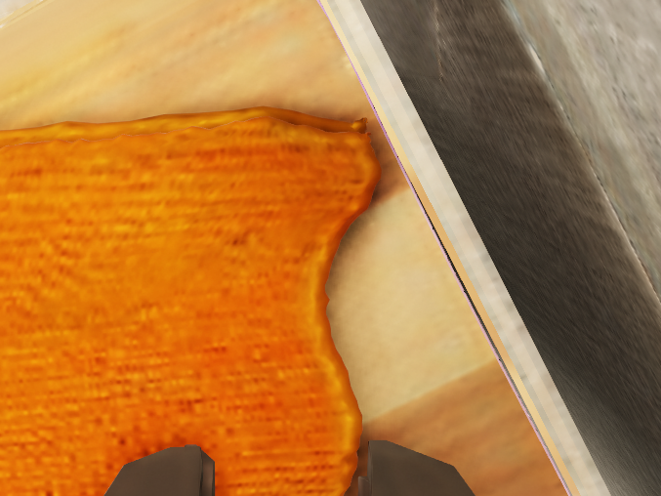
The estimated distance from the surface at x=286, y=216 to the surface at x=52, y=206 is 0.032 metres.
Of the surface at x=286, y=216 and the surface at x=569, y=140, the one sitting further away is the surface at x=569, y=140.
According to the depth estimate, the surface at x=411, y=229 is 0.145 metres from the camera.
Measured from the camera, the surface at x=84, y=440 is 0.138 metres away.
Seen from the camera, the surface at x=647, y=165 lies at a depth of 0.142 metres.
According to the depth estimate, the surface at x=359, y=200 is 0.136 metres from the camera.
